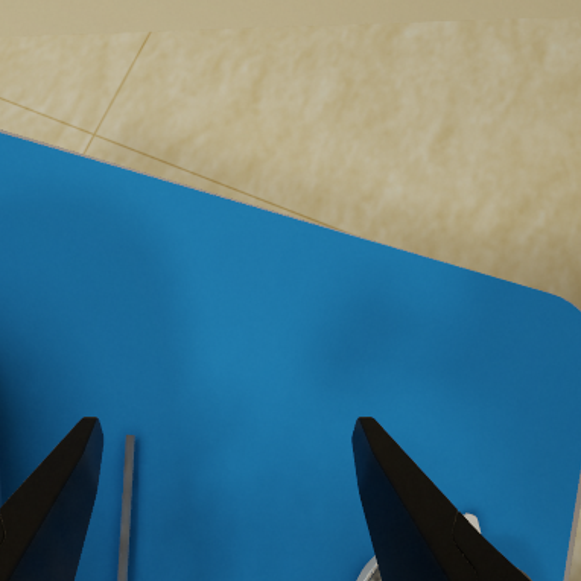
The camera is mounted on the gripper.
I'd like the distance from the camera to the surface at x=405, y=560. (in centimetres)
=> It's roughly 9.4 cm from the lens.
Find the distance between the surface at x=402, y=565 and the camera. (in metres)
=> Roughly 0.095 m from the viewpoint.
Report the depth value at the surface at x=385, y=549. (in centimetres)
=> Roughly 10.3 cm.
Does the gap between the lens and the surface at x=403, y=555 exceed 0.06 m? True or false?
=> true
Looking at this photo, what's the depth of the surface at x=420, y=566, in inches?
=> It's roughly 3.5 in from the lens.
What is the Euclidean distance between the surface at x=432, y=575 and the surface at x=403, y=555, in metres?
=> Estimated: 0.012 m.
